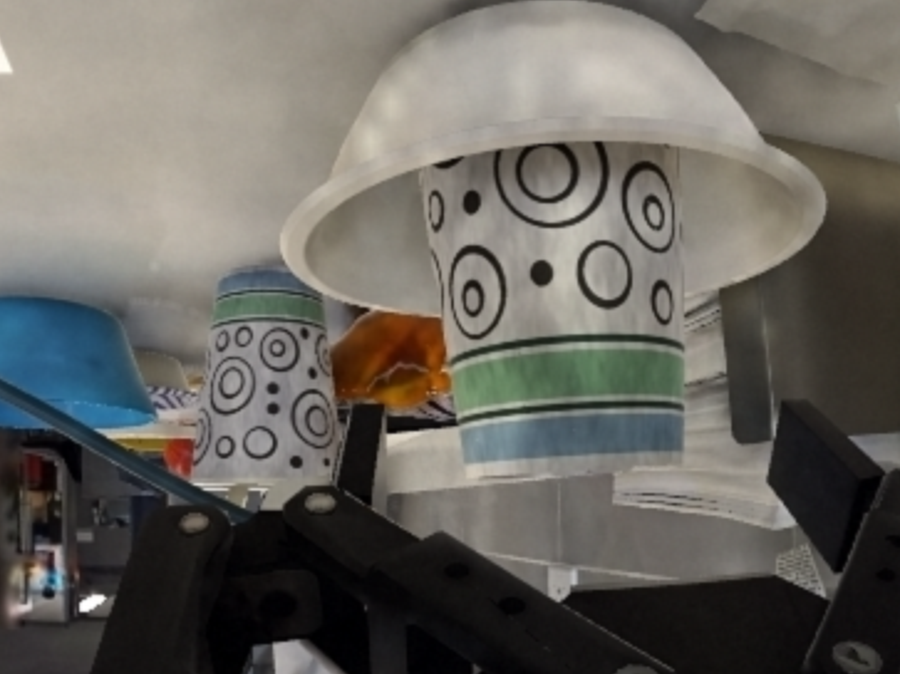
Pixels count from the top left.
[request] Operator question: how far should I jog the arm left/right and up/down to center on the cable at <58, 417>? Tell me briefly.
[reply] 0.188 m left and 0.053 m down, roughly.
[request] Quick one: is pixel <757, 271> leftward of the tool tip?
[reply] nope
[request] Fingers closer to pixel <655, 271> or pixel <313, 283>? Answer in a sentence.
[reply] It's pixel <655, 271> that's closer.
[request] Question for the scene: gripper goes 0.2 m ahead in its facing direction — is the cable at <58, 417> still beyond it?
[reply] nope
[request] In the wrist camera, up or down from the end effector centerline, how far is pixel <757, 271>? Answer in a sentence.
[reply] Pixel <757, 271> is 0.017 m up.
